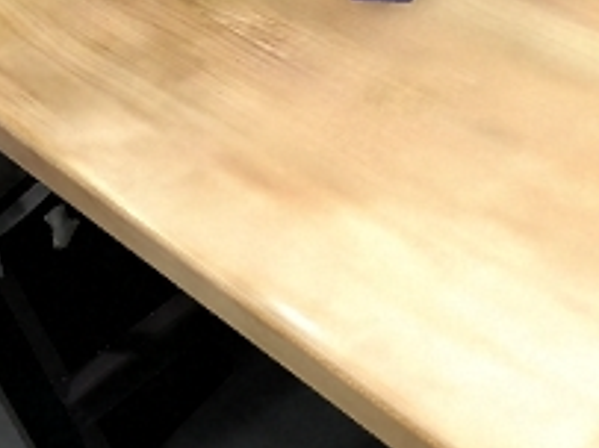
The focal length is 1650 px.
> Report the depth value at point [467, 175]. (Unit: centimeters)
80.1 centimeters
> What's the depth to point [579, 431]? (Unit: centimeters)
67.0 centimeters
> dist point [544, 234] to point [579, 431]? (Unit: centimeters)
11.8 centimeters
